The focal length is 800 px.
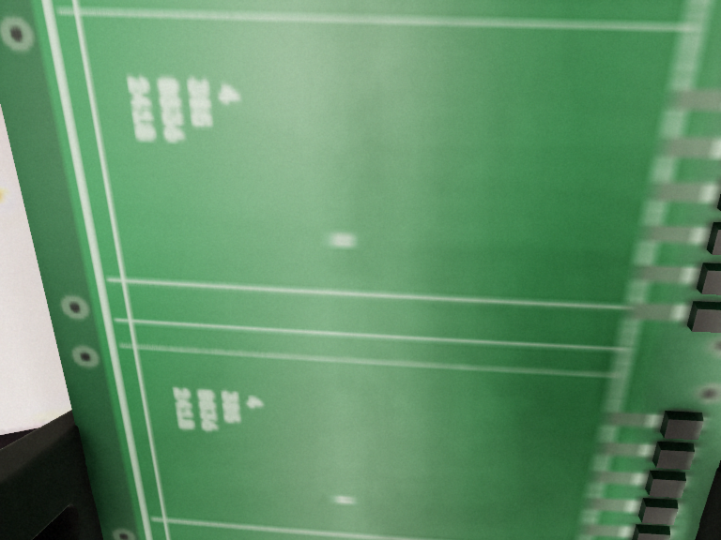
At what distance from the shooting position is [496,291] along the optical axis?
8.7 cm

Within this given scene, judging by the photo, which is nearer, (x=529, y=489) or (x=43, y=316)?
(x=529, y=489)

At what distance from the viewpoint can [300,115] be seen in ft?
0.258

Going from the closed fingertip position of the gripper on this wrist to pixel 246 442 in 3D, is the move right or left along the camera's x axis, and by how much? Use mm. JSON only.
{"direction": "left", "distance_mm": 18}

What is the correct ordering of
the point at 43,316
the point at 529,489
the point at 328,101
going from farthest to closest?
the point at 43,316 → the point at 529,489 → the point at 328,101

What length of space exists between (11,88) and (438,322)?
0.051 metres

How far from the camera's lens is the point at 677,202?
0.080 m

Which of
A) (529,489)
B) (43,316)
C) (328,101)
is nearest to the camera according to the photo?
(328,101)

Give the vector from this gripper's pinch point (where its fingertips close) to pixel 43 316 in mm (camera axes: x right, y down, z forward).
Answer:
(-62, -17, 30)

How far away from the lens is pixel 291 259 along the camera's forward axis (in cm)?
8.7

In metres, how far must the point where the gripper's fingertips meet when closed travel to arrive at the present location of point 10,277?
0.075

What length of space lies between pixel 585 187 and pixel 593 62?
0.50 inches

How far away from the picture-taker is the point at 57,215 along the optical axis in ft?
0.286

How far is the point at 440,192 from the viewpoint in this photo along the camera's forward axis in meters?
0.081

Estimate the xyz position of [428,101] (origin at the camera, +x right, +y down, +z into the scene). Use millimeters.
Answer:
(7, -16, 77)

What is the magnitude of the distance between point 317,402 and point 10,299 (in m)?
0.075

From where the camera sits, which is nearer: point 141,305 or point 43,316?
point 141,305

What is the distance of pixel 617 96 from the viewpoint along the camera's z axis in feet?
0.245

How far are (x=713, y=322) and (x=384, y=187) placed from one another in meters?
0.038

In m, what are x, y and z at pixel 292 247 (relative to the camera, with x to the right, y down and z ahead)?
(-0.007, -0.002, 0.086)

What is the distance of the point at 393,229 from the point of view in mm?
84

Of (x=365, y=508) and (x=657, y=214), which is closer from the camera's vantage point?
(x=657, y=214)

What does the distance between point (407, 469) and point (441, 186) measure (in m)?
0.039

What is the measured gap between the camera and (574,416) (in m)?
0.094

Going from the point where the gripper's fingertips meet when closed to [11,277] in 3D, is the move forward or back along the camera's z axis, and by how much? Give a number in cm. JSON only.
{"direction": "forward", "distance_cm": 2.6}

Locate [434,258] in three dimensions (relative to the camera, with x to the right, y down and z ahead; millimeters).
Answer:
(8, -1, 85)
